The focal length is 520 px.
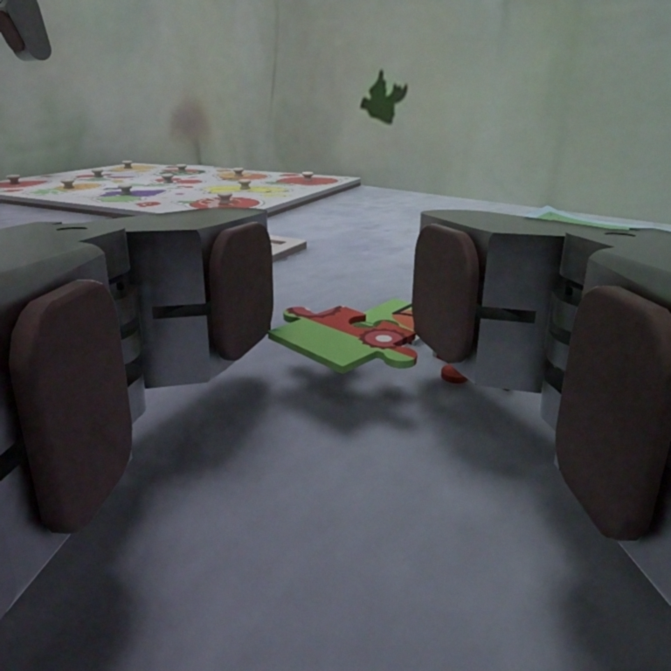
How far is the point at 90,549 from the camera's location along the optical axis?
9.9cm

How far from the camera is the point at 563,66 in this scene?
0.39 m

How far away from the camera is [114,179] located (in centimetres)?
50.0

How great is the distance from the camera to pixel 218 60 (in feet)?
2.10

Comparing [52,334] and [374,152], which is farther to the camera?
[374,152]

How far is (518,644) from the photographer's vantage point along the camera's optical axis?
0.269ft

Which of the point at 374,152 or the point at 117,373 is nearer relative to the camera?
the point at 117,373

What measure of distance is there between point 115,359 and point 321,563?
53 mm

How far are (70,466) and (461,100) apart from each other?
47.4cm

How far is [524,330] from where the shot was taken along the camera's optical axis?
0.11 metres

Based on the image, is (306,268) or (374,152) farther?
(374,152)

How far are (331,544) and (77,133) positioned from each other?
657mm

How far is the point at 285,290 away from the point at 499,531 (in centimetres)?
15.3

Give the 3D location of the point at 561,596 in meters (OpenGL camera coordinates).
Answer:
(0.039, -0.045, -0.090)

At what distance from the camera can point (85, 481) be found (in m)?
0.07

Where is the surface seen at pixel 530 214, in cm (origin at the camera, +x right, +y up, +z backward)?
(13.4, 8.3, -35.8)

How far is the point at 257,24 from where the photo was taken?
0.58 meters
